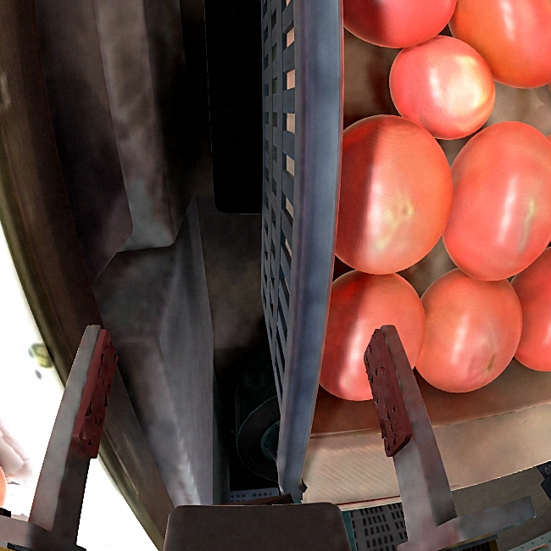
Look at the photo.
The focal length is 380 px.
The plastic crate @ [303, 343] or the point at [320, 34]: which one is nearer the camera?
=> the point at [320, 34]
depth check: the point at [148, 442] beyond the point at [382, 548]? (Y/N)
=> N
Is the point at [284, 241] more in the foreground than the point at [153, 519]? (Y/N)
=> Y
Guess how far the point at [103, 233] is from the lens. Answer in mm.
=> 378 mm or so.
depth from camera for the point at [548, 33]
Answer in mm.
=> The camera is 147 mm from the point at [548, 33].
